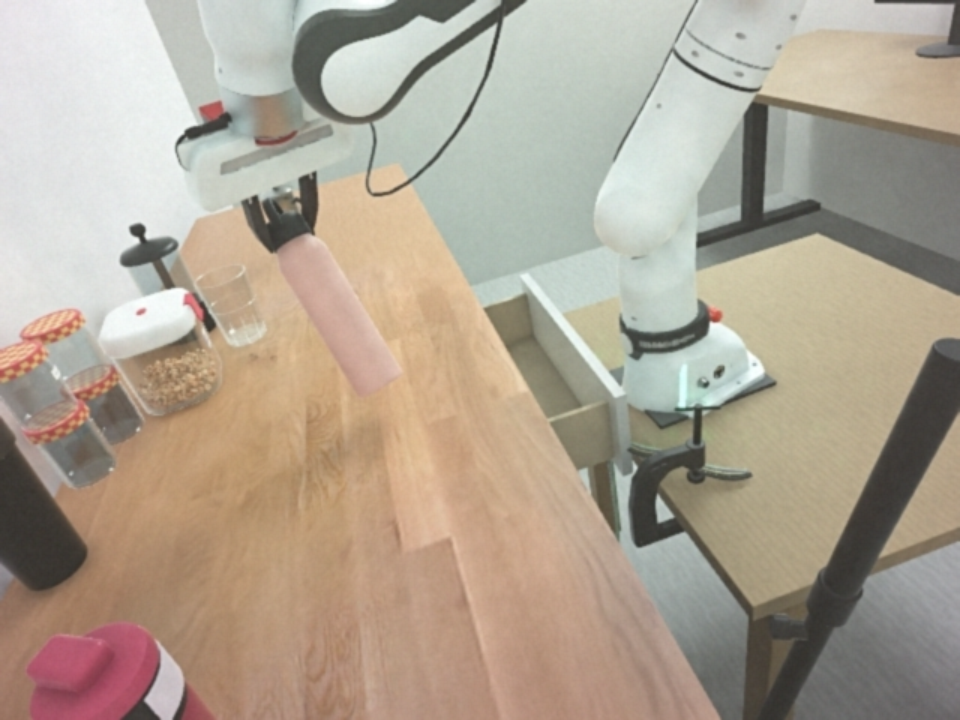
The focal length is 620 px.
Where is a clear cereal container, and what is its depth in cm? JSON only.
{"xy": [149, 362], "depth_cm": 91.8}
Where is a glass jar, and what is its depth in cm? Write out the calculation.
Location: (47, 389)
Edges: (23, 375), (55, 425)
Apparent size = √((55 - 23)² + (425 - 375)²) = 59 px
Actual size ≈ 7.5 cm
Depth = focal length · actual size / apparent size = 620 · 7.5 / 59 = 78.8 cm
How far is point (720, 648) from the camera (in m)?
1.260
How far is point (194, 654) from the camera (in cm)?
59.0
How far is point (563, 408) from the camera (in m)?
1.038
